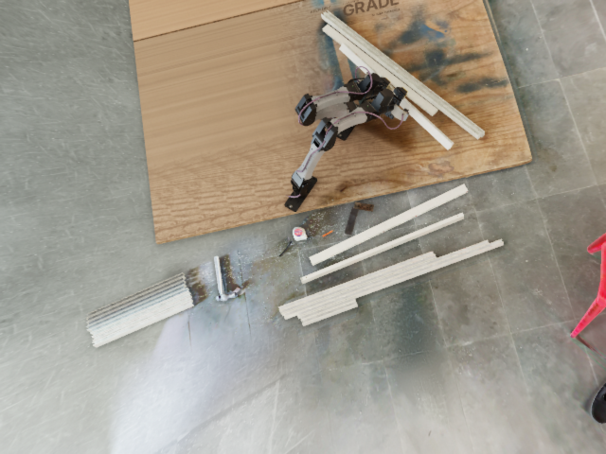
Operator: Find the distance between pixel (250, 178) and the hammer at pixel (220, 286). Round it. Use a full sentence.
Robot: The segment joining pixel (250, 178) and the hammer at pixel (220, 286) has a length of 0.6m.
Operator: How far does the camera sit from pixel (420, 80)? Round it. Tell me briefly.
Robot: The z-distance from the camera to pixel (420, 80) is 4.0m.
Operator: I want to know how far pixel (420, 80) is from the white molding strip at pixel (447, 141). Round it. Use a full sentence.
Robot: Measured in 3D, the distance from pixel (420, 80) to the white molding strip at pixel (447, 141) is 0.4m.
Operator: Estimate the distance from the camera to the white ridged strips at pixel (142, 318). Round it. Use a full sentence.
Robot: The white ridged strips at pixel (142, 318) have a depth from the camera of 3.8m.
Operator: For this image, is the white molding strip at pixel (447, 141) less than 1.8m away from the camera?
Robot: nope
